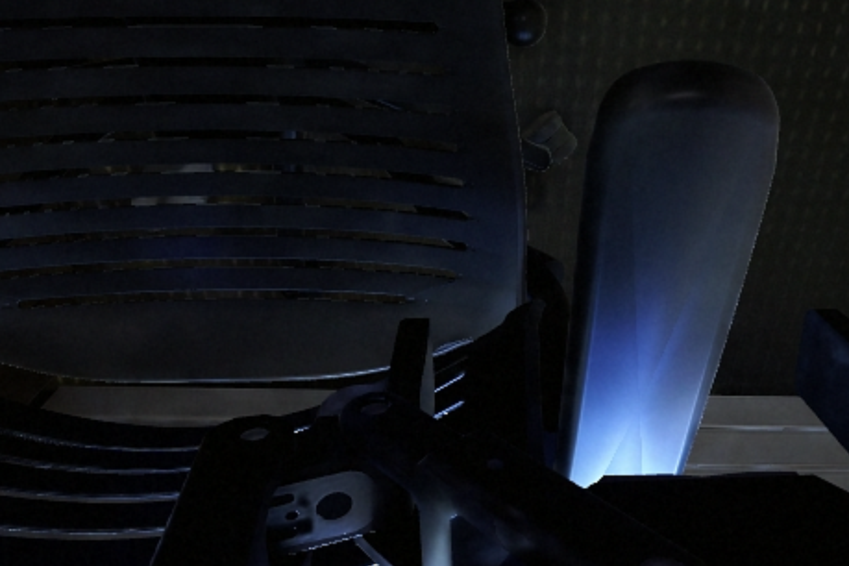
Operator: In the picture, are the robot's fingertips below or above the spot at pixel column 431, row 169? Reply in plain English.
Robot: The robot's fingertips appear below the spot at pixel column 431, row 169 in the picture.
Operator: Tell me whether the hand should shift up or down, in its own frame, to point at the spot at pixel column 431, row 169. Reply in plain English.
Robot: Move down.
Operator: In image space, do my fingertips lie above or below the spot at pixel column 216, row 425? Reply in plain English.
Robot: The fingertips appear above the spot at pixel column 216, row 425 in the frame.
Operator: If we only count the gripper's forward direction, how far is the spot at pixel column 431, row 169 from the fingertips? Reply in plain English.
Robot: Approx. 326 millimeters.
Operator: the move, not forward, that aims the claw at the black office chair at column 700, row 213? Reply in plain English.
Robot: Jog 31 millimeters right and 20 millimeters up.
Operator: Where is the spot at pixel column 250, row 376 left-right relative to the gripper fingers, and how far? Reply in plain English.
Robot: Around 214 millimeters left.
